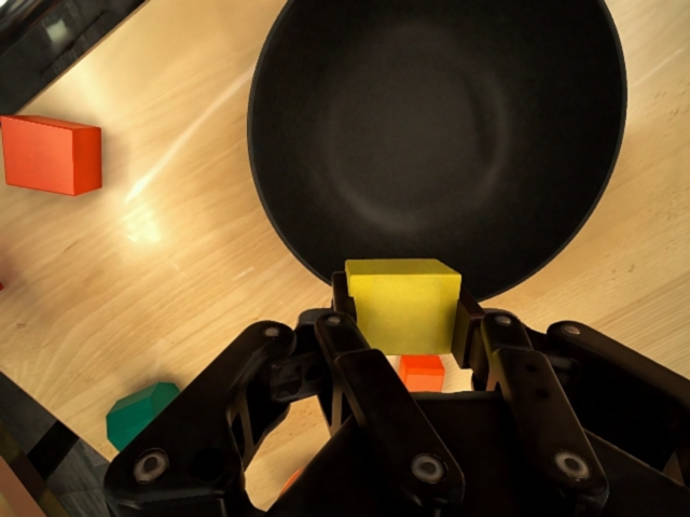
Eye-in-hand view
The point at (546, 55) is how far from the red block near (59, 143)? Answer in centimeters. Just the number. 25.4
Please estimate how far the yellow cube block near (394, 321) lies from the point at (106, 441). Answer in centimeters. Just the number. 29.0
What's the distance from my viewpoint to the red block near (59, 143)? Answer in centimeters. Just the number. 20.7
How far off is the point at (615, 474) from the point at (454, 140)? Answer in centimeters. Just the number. 19.9
